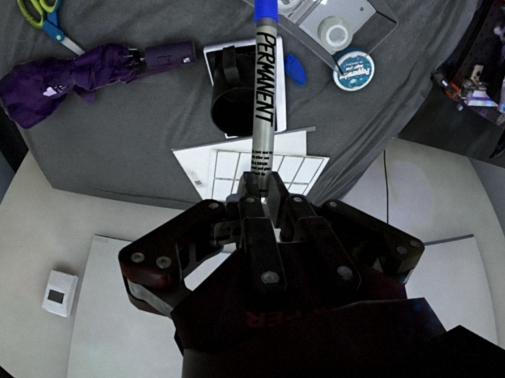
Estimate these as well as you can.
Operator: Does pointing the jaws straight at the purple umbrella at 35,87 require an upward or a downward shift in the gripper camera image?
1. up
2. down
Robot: 1.
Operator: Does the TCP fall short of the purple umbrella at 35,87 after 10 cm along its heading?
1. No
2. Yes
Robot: 2.
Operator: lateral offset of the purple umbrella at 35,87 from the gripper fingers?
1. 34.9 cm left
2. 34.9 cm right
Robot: 1.
